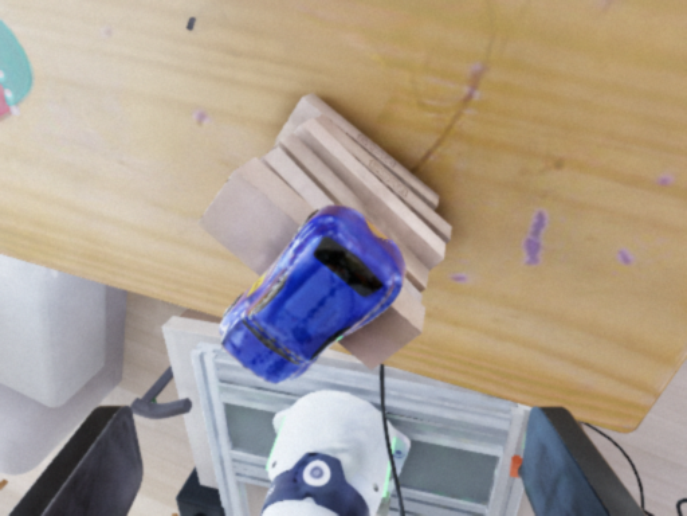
Lining up the fingers on the blue toy car @ (337, 284) means moving them 0.1 cm to the right and 2.7 cm up.
Aligning the claw with the wooden block @ (434, 218) in the tool frame takes 4.1 cm to the right and 2.4 cm up.
Along where the gripper points, the separation between its tips and the wooden block @ (434, 218) is 9.2 cm.
The distance separating the point at (321, 501) from the fingertips is 39.5 cm.
With the gripper as reference, the point at (499, 313) sits to the right.
Depth aside, aligning with the point at (279, 112) needs a move of 2.8 cm to the left and 6.7 cm up.
The forward offset of the blue toy car @ (337, 284) from the gripper's fingertips along the gripper's pointing direction is 1.2 cm.
Counting only the direction the gripper points, the point at (279, 112) is ahead of the jaw tips by 12.7 cm.
